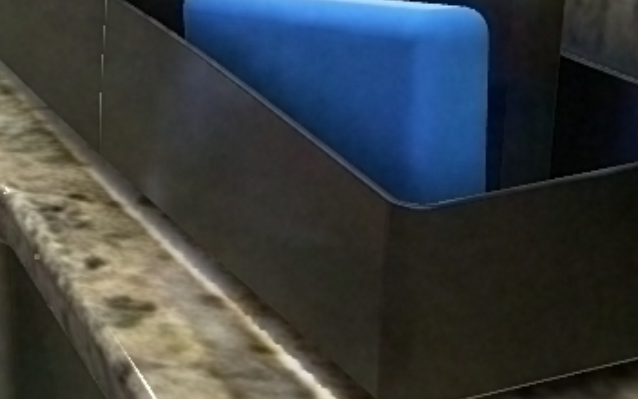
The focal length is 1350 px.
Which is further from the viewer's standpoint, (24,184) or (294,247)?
(24,184)

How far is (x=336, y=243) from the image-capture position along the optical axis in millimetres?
247

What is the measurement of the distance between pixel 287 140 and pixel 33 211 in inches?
4.13

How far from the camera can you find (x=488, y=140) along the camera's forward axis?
0.282 meters

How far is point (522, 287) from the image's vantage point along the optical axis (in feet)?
0.795

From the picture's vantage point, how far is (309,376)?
10.61 inches

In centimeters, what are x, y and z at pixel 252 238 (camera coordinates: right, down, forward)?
(-1.4, 0.8, 28.1)

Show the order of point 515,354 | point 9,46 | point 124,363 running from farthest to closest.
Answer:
point 9,46
point 124,363
point 515,354

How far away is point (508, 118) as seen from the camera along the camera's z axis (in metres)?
0.277

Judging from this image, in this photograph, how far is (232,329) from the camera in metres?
0.287

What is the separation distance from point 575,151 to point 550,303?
0.077 metres

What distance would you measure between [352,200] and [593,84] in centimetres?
9.0

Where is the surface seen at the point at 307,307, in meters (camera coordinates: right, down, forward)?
(-0.002, 0.021, 0.264)

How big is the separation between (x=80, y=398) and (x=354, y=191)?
0.359ft

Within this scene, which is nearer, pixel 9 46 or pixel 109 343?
pixel 109 343

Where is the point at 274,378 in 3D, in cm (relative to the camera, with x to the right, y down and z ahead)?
(-0.9, 3.6, 26.9)

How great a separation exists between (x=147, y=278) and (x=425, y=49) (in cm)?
10.6

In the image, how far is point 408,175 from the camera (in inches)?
9.38

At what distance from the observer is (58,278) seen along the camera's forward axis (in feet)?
1.022

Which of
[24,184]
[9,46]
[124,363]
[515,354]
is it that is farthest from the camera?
[9,46]

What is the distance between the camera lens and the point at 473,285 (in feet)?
0.776

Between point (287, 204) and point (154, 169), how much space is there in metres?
0.070

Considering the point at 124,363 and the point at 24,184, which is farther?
the point at 24,184
